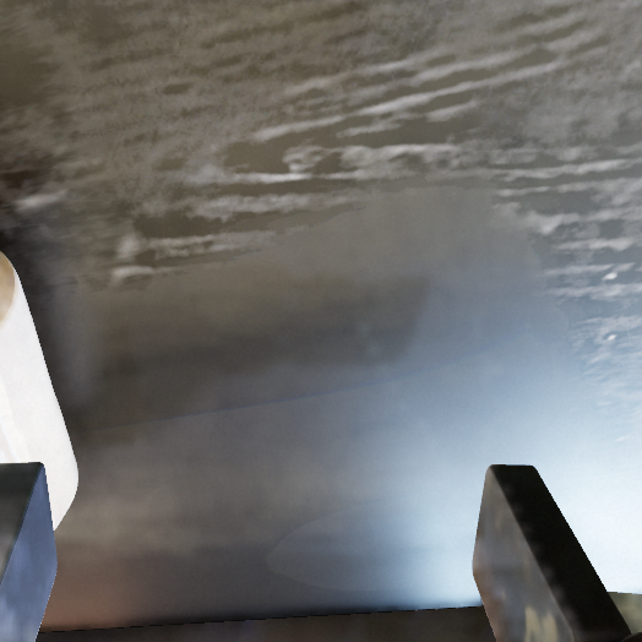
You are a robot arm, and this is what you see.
Prompt: Checking: how far is the surface at <366, 423> from my camera right now?
Options: 40.5 cm | 65.8 cm | 25.0 cm | 15.4 cm
Response: 25.0 cm

Prompt: Shift the hand to face the surface at <272, 105>: how much over and up or down?
Options: right: 0.4 cm; down: 5.2 cm | right: 0.4 cm; up: 5.2 cm
Response: right: 0.4 cm; up: 5.2 cm

Prompt: sideways offset the surface at <366, 423> vs gripper
Options: right: 3.6 cm | left: 3.6 cm
Response: right: 3.6 cm

Prompt: In the eye-in-hand camera, how far vertically is the surface at <439, 206> from the gripper's approach line?
Options: up: 2.8 cm | down: 2.8 cm
Response: up: 2.8 cm

